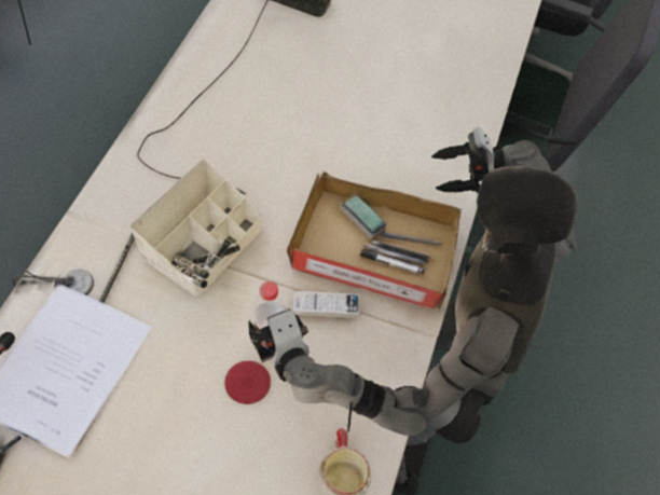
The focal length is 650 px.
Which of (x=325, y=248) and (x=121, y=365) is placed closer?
(x=121, y=365)

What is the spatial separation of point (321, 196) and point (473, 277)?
52.9 centimetres

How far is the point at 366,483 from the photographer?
3.565 feet

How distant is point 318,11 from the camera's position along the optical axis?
1.81 metres

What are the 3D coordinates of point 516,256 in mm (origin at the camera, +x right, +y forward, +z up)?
(286, 991, -14)

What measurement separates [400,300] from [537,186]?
1.760 feet

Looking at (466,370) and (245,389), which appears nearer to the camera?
(466,370)

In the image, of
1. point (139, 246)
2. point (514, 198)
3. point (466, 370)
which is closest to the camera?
point (514, 198)

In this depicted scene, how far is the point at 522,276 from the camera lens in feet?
3.32

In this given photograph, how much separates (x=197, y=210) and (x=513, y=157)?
651 mm

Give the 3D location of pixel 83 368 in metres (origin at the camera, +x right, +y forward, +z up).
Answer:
(-0.469, 1.224, -0.231)

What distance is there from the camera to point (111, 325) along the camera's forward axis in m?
1.28

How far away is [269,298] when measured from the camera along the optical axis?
1.09 m

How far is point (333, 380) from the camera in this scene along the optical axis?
1.05 m

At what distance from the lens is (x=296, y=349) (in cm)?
111.0

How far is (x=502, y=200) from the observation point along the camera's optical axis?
899 mm

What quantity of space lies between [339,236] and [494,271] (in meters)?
0.48
